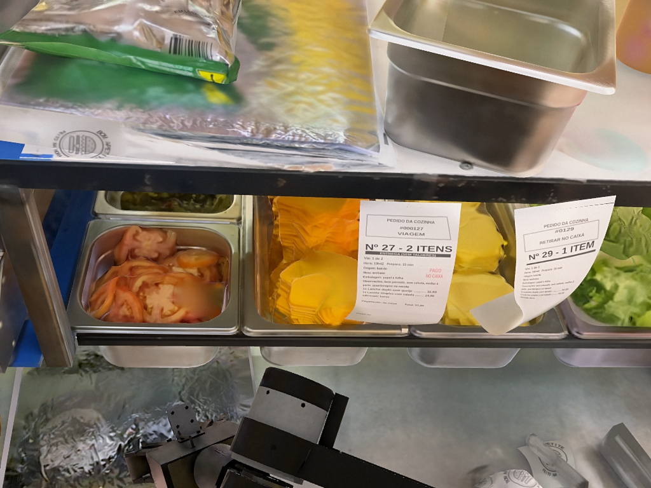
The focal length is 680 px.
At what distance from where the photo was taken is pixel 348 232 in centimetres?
84.0

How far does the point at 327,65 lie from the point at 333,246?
10.14 inches

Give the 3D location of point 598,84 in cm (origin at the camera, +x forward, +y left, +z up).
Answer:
(46.6, -18.6, 10.8)

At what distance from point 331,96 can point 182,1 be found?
0.478 ft

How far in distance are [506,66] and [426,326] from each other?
1.194 feet

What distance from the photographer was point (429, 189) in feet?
1.839

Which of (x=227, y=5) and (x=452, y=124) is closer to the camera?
(x=452, y=124)

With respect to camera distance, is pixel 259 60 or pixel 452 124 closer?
pixel 452 124

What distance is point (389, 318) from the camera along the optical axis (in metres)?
0.686

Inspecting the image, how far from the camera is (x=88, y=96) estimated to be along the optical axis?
0.556 m

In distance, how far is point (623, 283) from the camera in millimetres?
846

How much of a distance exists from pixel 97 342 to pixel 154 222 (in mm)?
179

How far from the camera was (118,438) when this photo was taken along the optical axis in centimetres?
85.5

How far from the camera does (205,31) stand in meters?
0.556

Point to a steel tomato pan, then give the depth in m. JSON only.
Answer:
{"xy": [194, 236], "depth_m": 0.850}

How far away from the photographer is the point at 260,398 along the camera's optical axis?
533mm

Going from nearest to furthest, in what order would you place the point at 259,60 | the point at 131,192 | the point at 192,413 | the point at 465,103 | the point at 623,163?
the point at 465,103
the point at 623,163
the point at 259,60
the point at 192,413
the point at 131,192

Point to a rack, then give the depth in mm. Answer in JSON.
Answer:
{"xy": [599, 171], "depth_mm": 575}

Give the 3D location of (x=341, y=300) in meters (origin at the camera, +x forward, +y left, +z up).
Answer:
(0.767, -0.017, -0.063)
